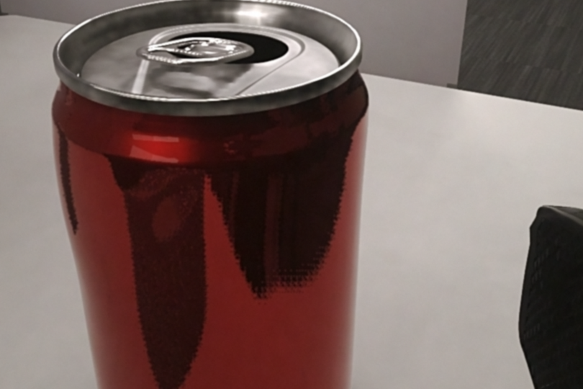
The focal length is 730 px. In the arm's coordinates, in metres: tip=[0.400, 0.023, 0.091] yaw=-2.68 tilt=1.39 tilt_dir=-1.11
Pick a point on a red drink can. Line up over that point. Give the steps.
Red drink can: pixel (237, 140)
Spot straight below the gripper: below the image
Error right in the image ~ 0.002 m
Error up in the image ~ 0.009 m
Image right, in the arm's axes = (cos(yaw), sin(yaw)) = (cos(-2.68), sin(-2.68)) = (-0.895, -0.445)
Image up, in the arm's axes = (-sin(yaw), cos(yaw)) = (0.445, -0.895)
Move = error right * image right + error up * image up = 0.002 * (-0.895, -0.445) + 0.009 * (0.445, -0.895) = (0.002, -0.009) m
New position = tip + move = (0.400, 0.023) + (0.002, -0.009) = (0.402, 0.014) m
Length of the move = sqrt(0.002**2 + (-0.009)**2) = 0.009 m
Lined up before the move (within 0.02 m)? 0.009 < 0.02, so yes
